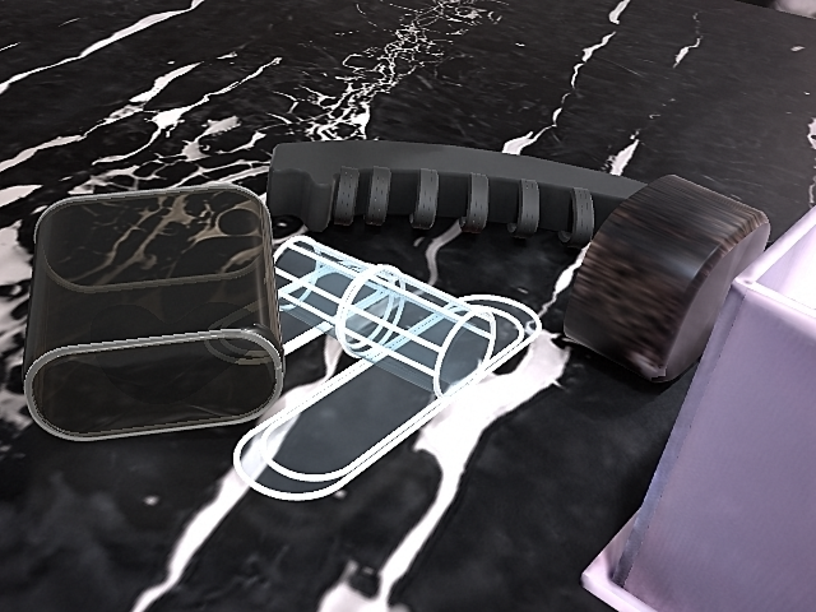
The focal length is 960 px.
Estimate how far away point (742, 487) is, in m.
0.13
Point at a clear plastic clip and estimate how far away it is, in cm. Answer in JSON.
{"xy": [421, 323], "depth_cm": 17.3}
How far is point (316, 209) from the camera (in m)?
0.23
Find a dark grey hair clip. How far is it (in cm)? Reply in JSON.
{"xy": [328, 175], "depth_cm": 22.9}
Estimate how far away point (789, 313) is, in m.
0.12
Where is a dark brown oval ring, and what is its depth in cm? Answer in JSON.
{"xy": [655, 284], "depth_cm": 18.0}
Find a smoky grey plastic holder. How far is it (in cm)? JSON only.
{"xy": [208, 330], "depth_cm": 15.6}
